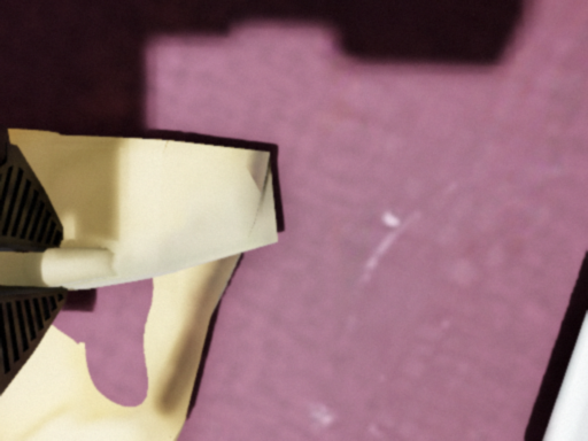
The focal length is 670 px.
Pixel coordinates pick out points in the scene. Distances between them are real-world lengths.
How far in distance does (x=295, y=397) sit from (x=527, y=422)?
0.249ft

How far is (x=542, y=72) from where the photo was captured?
207 mm

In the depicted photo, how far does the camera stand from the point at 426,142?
0.695 feet

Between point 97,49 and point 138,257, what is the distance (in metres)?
0.071

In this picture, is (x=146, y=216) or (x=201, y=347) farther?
(x=201, y=347)

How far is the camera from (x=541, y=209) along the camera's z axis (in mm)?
212

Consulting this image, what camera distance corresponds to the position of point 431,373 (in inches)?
8.65

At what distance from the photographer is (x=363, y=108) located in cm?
21.2

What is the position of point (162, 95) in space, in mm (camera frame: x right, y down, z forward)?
(-42, -40, 216)

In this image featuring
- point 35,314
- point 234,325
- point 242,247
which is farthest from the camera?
point 234,325

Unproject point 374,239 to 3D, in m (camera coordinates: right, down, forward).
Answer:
(0.026, 0.006, 0.216)

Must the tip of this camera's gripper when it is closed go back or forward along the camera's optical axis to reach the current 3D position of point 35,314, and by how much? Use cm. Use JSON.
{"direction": "back", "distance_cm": 2.1}

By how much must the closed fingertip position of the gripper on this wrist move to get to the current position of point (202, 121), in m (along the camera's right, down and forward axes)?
(0.051, -0.046, 0.016)

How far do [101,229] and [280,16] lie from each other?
8.5 centimetres

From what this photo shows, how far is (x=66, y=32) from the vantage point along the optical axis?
0.215 m

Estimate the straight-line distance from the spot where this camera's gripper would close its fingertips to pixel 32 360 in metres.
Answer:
0.043

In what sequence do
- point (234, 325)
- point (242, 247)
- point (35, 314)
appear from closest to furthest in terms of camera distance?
point (35, 314) < point (242, 247) < point (234, 325)

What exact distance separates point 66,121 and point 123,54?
0.094ft

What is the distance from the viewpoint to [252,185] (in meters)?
0.201

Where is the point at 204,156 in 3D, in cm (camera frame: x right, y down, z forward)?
(-2.6, -1.9, 19.7)

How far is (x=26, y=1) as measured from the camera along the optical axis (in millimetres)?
215

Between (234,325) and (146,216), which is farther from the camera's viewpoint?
(234,325)

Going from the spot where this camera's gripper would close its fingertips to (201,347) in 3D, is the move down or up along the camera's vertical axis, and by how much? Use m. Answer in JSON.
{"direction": "down", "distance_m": 0.026}

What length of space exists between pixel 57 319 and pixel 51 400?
0.088ft

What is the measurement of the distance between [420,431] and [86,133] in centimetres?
14.7

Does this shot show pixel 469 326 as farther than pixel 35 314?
Yes

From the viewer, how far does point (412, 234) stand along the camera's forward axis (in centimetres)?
21.5
